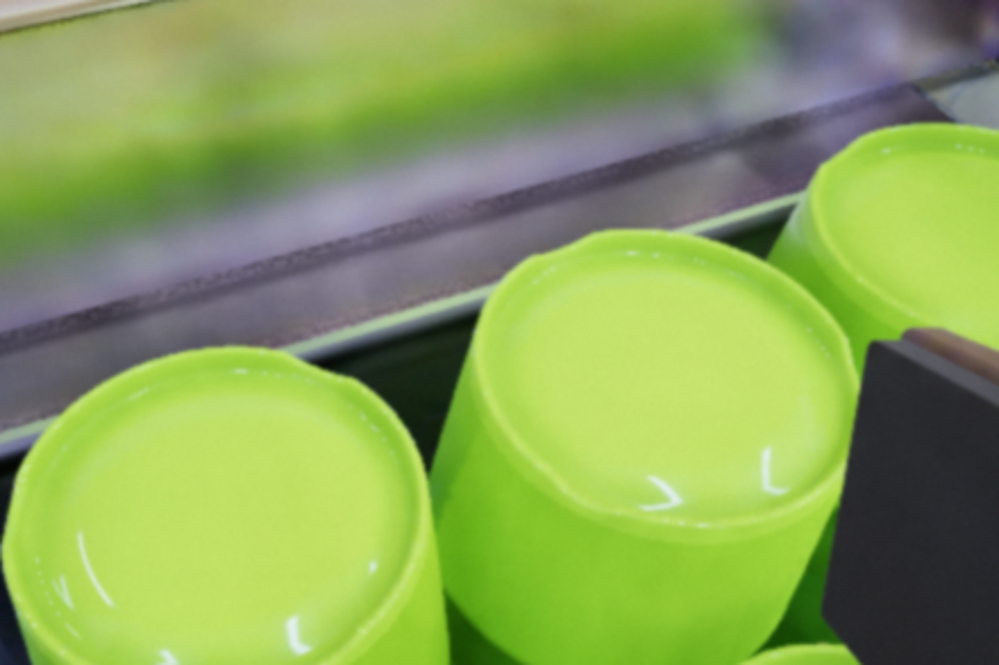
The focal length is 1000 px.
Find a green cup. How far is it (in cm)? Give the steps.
Location: (309, 623)
Endpoints: (31, 663), (435, 535)
Apparent size = √((435 - 31)² + (663 - 535)²) = 424 px
True size ≈ 8.8 cm
Depth = focal length × true size / apparent size = 1000 × 8.8 / 424 = 20.8 cm
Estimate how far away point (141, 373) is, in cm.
24.4
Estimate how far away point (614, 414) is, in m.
0.23
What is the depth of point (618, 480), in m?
0.22
